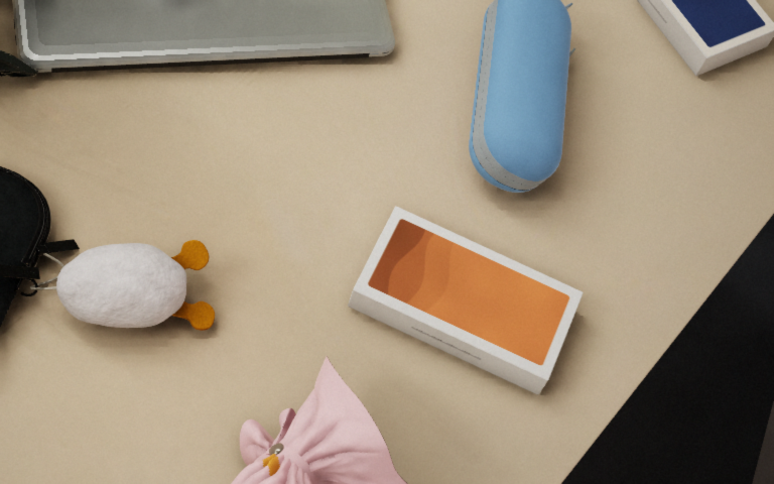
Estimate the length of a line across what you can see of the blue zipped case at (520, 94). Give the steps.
Actual size ≈ 7.8 cm
Edges: (475, 89), (566, 99)
Apparent size = √((566 − 475)² + (99 − 89)²) = 92 px
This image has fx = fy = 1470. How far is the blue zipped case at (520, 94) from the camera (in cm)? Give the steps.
Distance = focal length × actual size ÷ apparent size = 1470 × 7.8 ÷ 92 = 124.6 cm
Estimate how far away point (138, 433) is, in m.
1.08
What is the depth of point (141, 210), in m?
1.18
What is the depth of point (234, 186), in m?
1.21
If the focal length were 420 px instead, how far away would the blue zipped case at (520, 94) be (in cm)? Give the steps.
Distance = focal length × actual size ÷ apparent size = 420 × 7.8 ÷ 92 = 35.6 cm
